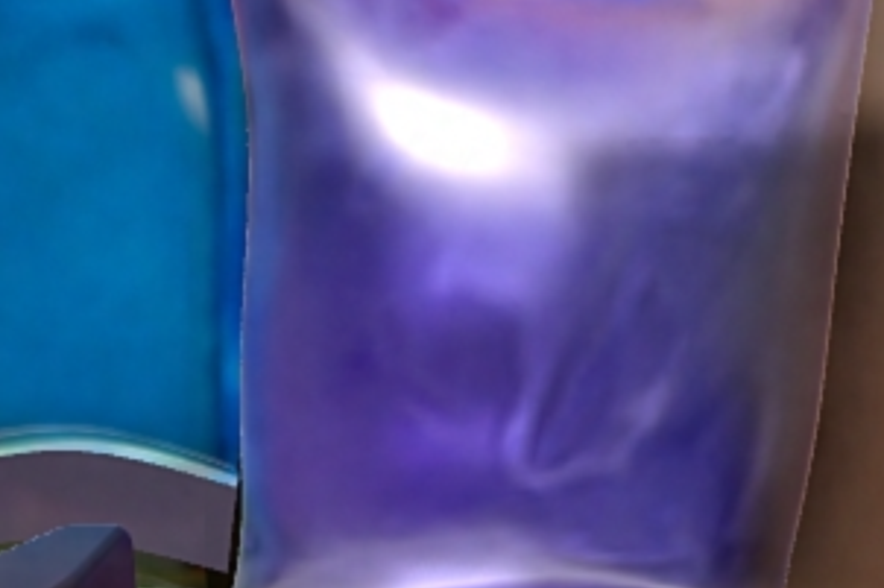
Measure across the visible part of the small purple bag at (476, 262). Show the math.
Physical span ≈ 5.2 cm
Edges: (246, 265), (837, 259)
Apparent span = sqrt((837 - 246)^2 + (265 - 259)^2) = 591 px
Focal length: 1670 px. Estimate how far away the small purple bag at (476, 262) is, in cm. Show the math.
Depth = focal length * physical span / apparent span = 1670 * 5.2 / 591 = 14.7 cm
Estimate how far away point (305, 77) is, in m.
0.133
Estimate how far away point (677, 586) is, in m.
0.158
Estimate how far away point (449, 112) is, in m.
0.135
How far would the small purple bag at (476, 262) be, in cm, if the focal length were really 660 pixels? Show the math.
Depth = focal length * physical span / apparent span = 660 * 5.2 / 591 = 5.8 cm
